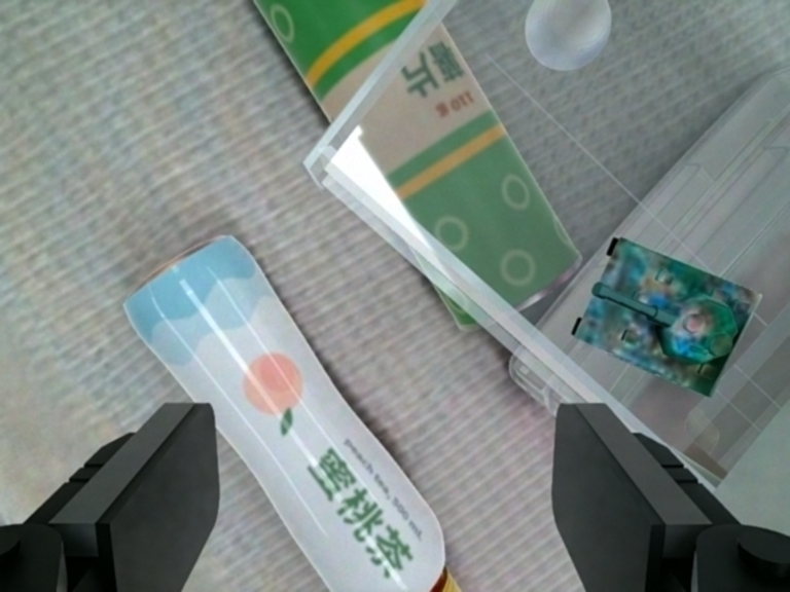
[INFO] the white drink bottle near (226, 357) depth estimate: 26.5 centimetres
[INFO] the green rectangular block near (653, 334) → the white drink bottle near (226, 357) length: 17.0 centimetres
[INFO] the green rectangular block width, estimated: 3.4 centimetres
